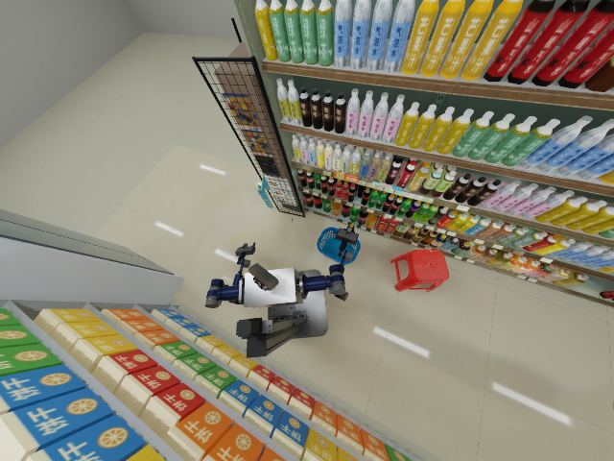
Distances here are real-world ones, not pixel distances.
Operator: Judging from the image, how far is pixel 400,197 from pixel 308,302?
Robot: 115 cm
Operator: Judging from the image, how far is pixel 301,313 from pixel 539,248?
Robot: 180 cm
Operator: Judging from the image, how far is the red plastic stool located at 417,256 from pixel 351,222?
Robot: 74 cm
